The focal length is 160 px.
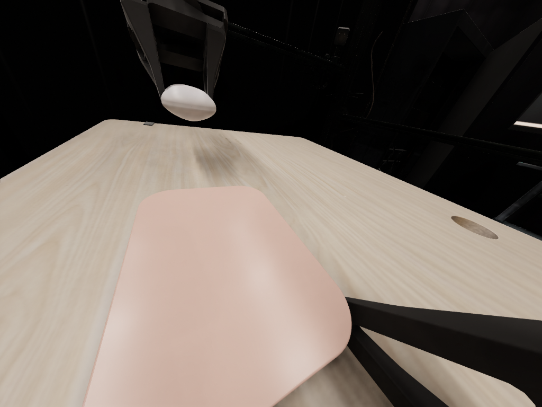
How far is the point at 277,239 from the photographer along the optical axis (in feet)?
0.313

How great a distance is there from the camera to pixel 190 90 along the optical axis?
156 millimetres

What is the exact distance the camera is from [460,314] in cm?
5.1

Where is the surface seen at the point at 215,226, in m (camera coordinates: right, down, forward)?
(-0.033, 0.013, 0.096)

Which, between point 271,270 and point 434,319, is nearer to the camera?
point 434,319

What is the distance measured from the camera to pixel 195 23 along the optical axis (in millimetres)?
168

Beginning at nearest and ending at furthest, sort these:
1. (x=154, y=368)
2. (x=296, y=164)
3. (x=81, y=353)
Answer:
(x=154, y=368), (x=81, y=353), (x=296, y=164)

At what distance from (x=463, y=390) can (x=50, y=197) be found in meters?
0.308

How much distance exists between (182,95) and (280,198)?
14.6 cm

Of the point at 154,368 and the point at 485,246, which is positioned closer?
the point at 154,368

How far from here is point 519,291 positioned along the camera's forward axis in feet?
0.462

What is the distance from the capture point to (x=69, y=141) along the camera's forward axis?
0.796 feet

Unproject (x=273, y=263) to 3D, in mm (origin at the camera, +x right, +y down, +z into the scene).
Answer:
(1, 30, 81)

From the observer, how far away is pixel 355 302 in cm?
7.3

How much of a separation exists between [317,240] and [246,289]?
99 millimetres

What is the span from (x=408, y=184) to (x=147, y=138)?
1.835 ft

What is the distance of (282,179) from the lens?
260mm
